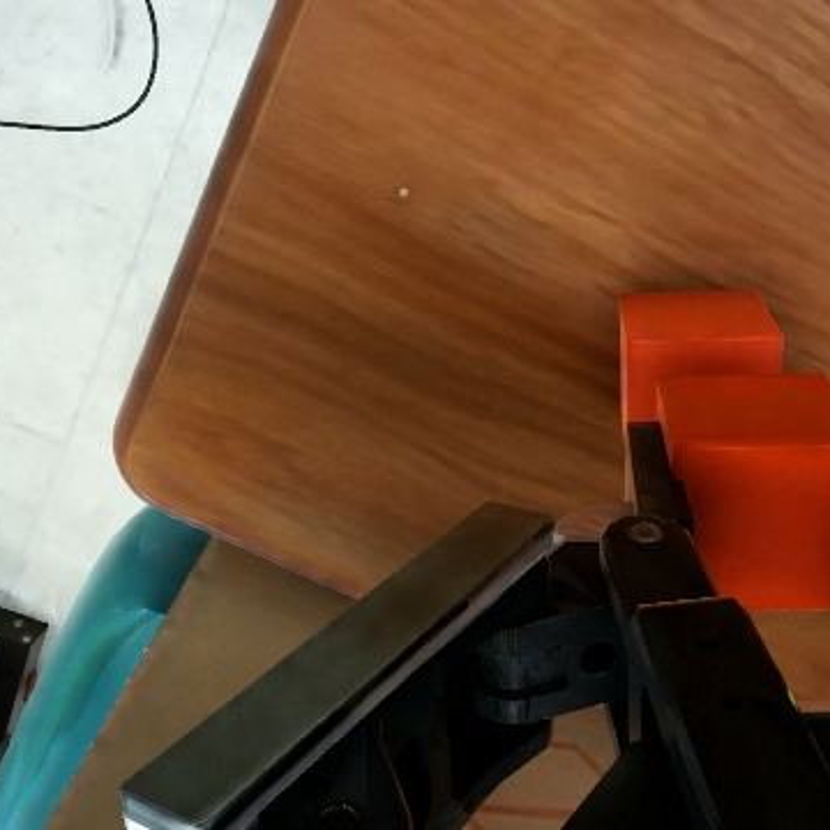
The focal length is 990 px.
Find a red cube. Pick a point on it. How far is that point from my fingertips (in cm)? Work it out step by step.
Where the fingertips would meet: pixel (743, 471), depth: about 17.2 cm
Red cube: pixel (782, 549), depth: about 15.0 cm
Ahead = object depth - fingertip depth = 15.0 - 17.2 = -2.2 cm
Right of the fingertips: about 0.1 cm
Down from the fingertips: about 1.1 cm
Straight-line distance = sqrt(ahead^2 + right^2 + down^2) = sqrt((-2.2)^2 + 0.1^2 + 1.1^2) = 2.5 cm
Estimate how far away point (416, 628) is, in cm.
10.2
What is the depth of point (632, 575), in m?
0.117
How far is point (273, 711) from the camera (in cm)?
9.0
